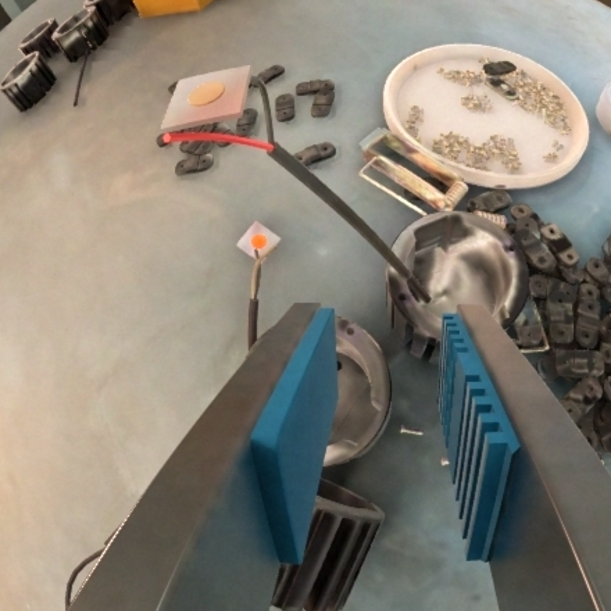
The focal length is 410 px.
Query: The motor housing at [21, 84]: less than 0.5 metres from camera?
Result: yes
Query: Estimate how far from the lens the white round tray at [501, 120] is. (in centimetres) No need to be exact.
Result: 19 centimetres, roughly.
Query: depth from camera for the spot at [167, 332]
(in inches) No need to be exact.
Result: 7 inches or so.
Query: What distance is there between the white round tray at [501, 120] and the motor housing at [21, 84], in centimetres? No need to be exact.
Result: I'd say 41 centimetres.
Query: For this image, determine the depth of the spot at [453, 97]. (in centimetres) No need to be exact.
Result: Around 21 centimetres.
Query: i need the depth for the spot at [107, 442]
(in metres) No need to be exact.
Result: Around 0.18 metres.
